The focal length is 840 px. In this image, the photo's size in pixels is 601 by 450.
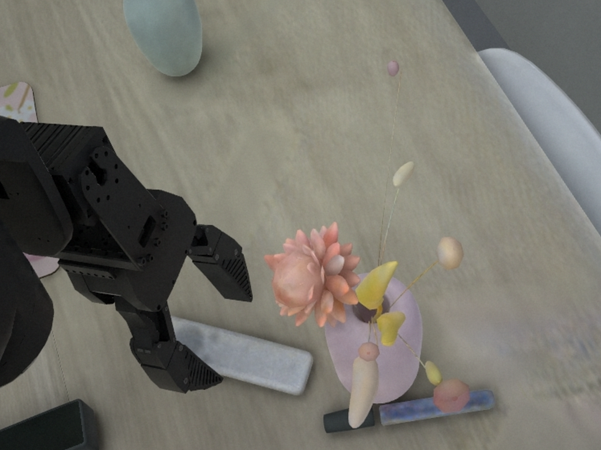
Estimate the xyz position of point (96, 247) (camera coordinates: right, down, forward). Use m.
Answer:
(-0.132, 0.014, 0.546)

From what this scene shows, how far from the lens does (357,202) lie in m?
0.814

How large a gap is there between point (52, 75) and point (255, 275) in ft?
1.155

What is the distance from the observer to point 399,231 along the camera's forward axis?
0.793 metres

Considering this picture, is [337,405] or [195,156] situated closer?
[337,405]

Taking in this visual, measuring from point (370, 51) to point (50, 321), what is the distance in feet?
1.790

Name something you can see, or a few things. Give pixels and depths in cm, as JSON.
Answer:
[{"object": "pale green vase", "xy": [167, 40], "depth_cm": 84.0}]

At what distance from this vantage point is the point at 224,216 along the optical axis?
32.41 inches

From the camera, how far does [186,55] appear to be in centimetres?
87.1

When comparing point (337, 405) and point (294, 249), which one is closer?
point (294, 249)

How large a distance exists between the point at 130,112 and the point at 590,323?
50.9 centimetres

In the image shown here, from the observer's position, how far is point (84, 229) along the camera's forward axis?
1.833 ft

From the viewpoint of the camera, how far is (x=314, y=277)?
529mm

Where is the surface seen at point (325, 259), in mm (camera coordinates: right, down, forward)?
(16, 23, 545)

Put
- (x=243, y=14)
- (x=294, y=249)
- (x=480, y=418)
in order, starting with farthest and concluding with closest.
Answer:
(x=243, y=14)
(x=480, y=418)
(x=294, y=249)

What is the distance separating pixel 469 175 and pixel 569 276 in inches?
5.38

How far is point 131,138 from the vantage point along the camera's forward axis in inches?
34.79

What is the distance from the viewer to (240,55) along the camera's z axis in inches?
36.32
